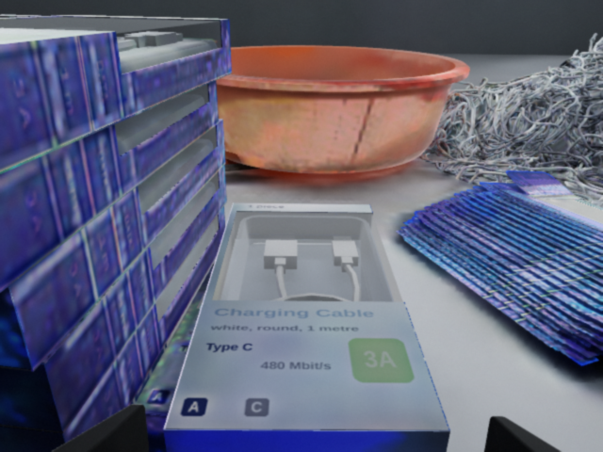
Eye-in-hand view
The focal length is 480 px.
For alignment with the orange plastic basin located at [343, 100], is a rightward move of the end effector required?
yes

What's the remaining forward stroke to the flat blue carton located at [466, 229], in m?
0.268 m

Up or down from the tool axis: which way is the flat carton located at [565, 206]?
down

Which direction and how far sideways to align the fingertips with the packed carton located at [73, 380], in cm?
left: 5.8 cm

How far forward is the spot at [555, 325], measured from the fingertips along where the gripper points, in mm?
158 mm

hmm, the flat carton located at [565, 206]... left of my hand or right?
right

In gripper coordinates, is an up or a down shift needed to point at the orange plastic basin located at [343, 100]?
up

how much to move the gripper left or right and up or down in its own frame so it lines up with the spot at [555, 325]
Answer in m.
right: 0.138 m, down: 0.062 m

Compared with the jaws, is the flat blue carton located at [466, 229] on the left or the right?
right

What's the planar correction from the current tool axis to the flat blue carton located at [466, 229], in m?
right: 0.119 m, down: 0.042 m

